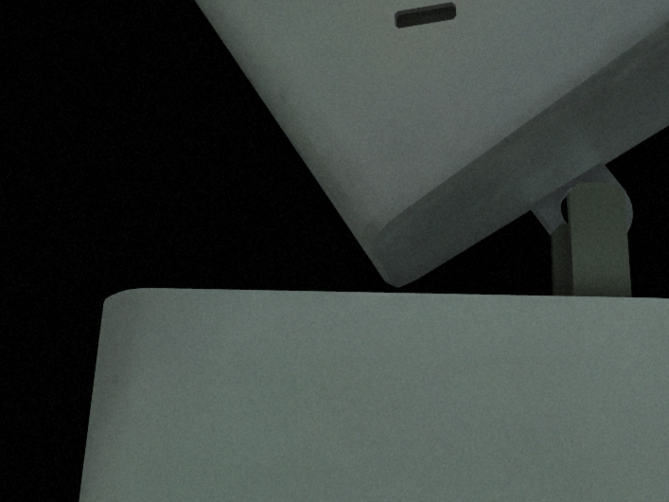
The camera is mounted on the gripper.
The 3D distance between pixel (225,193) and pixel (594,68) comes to 2 inches.
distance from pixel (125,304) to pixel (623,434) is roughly 2 inches
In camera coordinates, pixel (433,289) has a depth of 5 inches.
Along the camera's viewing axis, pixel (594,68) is 4 inches out.
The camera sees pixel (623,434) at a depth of 4 inches.
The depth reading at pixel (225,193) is 6 inches.
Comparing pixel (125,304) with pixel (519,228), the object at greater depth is pixel (519,228).
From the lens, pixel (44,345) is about 5 inches away.
